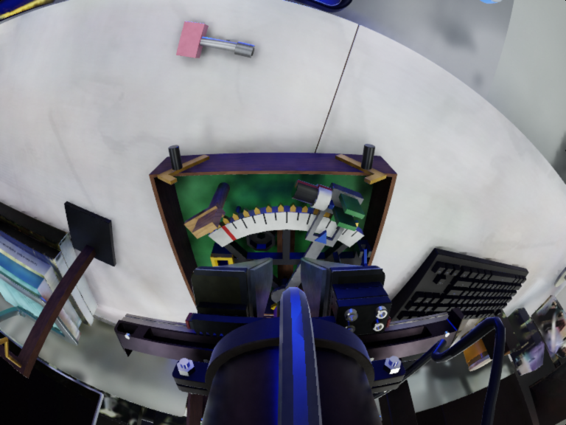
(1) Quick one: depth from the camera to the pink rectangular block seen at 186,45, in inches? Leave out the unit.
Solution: 6.0
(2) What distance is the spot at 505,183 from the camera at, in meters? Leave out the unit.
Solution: 0.233
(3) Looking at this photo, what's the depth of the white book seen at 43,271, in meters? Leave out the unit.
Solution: 0.237
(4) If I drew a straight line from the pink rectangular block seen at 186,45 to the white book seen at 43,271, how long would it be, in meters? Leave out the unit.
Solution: 0.377
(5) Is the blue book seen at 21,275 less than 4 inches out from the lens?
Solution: No.
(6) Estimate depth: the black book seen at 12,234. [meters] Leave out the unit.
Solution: 0.227
